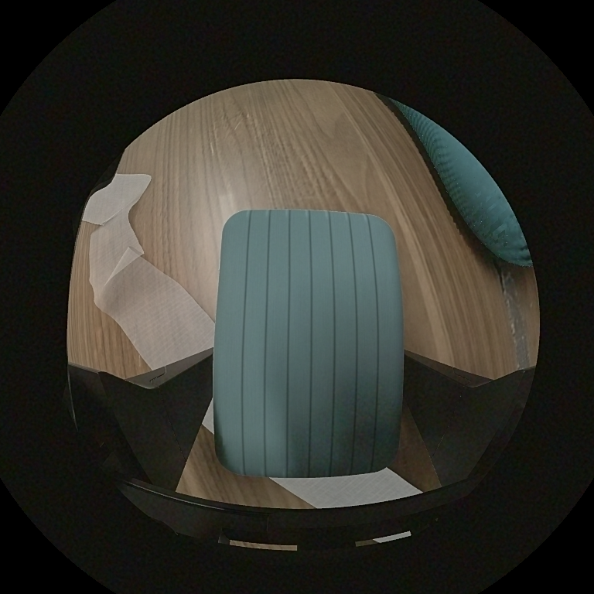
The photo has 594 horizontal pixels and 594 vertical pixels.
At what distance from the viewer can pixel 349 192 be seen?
14.6cm

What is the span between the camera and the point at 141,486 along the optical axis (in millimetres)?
35

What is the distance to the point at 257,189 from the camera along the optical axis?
14.7 centimetres

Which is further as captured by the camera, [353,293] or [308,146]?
[308,146]

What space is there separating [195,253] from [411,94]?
148mm

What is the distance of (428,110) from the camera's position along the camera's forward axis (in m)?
0.011

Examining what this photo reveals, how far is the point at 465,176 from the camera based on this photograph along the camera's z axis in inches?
4.13

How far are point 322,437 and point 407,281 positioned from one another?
0.334 feet

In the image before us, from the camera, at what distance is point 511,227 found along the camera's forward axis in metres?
0.091

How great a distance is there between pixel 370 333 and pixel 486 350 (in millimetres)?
113

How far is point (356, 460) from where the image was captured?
76 millimetres

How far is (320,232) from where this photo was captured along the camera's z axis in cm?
9.4

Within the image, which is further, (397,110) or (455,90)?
(397,110)

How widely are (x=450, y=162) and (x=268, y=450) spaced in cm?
18.2

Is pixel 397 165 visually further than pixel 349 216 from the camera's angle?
Yes

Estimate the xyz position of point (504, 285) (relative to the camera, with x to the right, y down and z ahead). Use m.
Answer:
(0.157, -0.008, 0.133)

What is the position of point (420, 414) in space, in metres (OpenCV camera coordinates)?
(0.052, 0.049, 0.083)

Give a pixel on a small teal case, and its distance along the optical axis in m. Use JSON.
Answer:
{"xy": [313, 340], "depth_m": 0.085}
